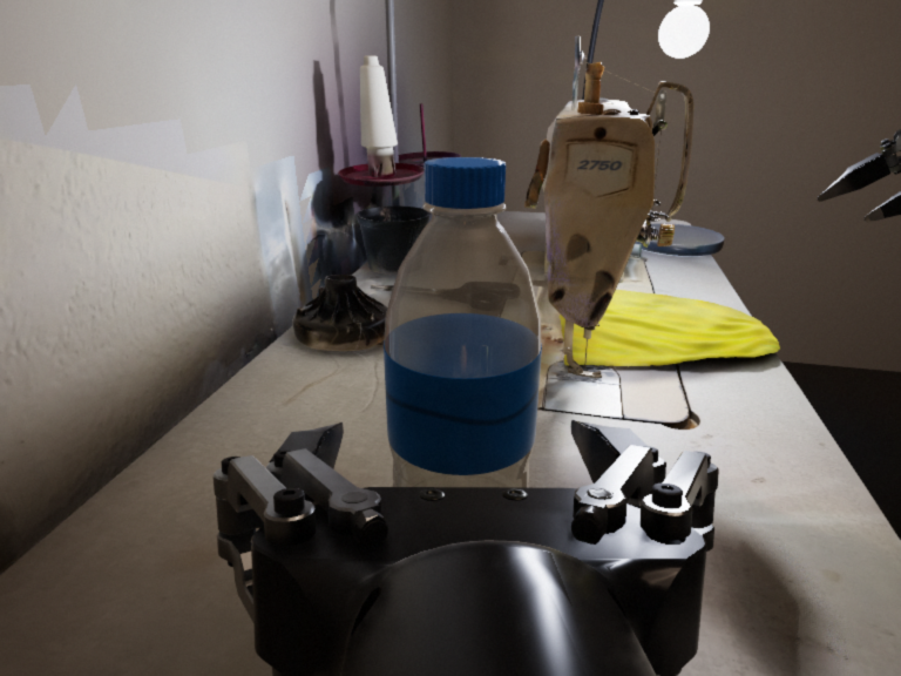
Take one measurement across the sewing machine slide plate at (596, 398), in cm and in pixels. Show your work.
Real size ≈ 6.4 cm
Edge pixels: (545, 394), (620, 402)
Apparent size = √((620 - 545)² + (402 - 394)²) = 75 px
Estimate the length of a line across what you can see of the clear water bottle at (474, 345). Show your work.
Real size ≈ 6.1 cm
Edge pixels: (383, 345), (541, 345)
Apparent size = 541 - 383 = 158 px
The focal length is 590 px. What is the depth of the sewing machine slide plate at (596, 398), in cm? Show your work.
Distance from the camera = focal length × real size / apparent size = 590 × 6.4 / 75 = 50.3 cm
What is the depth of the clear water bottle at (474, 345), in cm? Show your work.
Distance from the camera = focal length × real size / apparent size = 590 × 6.1 / 158 = 22.8 cm
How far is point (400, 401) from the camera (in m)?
0.233
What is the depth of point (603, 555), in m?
0.115
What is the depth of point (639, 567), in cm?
11.2
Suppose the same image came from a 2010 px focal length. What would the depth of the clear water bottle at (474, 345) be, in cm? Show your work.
Distance from the camera = focal length × real size / apparent size = 2010 × 6.1 / 158 = 77.6 cm
